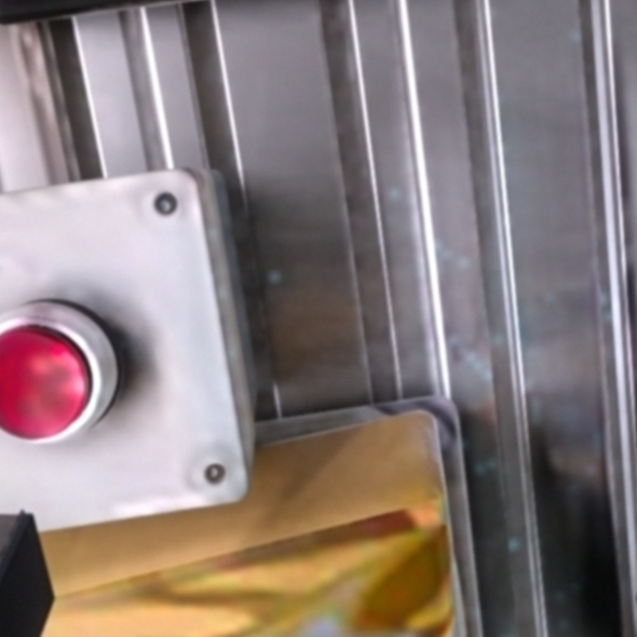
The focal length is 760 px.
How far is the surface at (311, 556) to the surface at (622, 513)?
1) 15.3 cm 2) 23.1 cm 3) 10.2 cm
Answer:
1) 15.3 cm
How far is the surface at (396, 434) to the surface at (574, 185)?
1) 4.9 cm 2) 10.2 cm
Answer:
2) 10.2 cm
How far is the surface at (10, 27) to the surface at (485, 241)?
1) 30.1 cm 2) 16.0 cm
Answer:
2) 16.0 cm
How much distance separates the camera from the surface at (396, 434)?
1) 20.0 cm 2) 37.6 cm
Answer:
1) 20.0 cm
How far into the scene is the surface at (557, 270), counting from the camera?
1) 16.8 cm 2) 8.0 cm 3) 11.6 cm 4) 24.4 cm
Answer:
4) 24.4 cm
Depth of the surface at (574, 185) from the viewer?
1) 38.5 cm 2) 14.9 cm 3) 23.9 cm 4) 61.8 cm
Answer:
3) 23.9 cm
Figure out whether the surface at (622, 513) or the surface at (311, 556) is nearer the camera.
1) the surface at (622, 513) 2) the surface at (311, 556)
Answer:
2) the surface at (311, 556)
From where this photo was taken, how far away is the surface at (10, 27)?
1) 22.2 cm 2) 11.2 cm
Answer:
1) 22.2 cm
